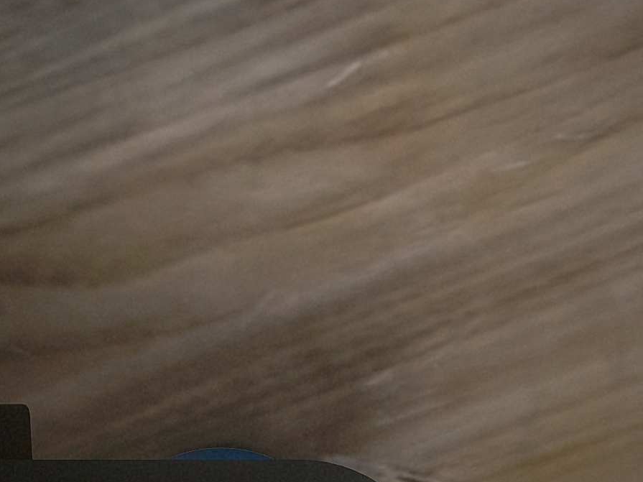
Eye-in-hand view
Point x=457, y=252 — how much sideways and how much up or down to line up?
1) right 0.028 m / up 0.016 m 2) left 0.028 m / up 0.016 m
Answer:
1
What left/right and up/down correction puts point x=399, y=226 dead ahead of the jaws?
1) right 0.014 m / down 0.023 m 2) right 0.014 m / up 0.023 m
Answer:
2
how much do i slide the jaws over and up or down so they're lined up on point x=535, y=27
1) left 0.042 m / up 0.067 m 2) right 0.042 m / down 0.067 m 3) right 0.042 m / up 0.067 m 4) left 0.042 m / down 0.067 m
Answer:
3
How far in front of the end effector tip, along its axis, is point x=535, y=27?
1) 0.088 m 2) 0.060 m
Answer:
2
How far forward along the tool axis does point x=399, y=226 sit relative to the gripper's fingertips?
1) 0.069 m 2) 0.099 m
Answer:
1
